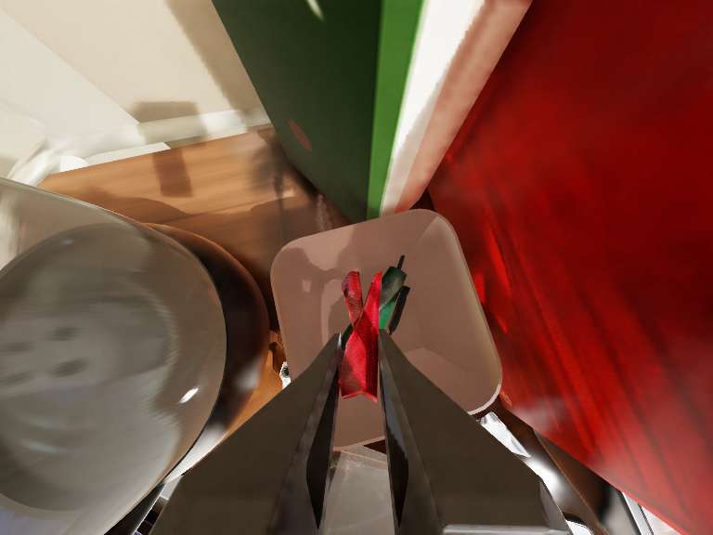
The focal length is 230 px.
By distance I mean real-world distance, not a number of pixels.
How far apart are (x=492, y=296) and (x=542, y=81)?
10.1 centimetres

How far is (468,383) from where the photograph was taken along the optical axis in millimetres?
118

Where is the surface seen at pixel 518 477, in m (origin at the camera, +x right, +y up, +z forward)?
(0.027, -0.035, 0.037)

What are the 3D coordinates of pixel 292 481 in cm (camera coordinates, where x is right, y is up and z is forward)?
(-1.2, -4.2, 4.4)

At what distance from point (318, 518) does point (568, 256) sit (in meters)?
0.121

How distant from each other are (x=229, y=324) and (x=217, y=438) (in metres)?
0.066

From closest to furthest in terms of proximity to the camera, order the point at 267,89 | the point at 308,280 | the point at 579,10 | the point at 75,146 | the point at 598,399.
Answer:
the point at 579,10, the point at 598,399, the point at 267,89, the point at 308,280, the point at 75,146

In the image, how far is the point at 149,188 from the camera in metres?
0.189

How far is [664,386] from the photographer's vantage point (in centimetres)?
6.4

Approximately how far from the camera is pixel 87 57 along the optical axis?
147mm

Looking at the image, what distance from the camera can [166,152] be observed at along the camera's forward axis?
0.637ft

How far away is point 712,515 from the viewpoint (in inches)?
2.41

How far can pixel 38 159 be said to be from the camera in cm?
19.7

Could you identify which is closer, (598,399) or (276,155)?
(598,399)

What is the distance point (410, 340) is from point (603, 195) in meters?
0.128

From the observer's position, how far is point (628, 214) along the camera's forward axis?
62 mm

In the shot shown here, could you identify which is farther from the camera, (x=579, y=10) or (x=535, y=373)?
(x=535, y=373)
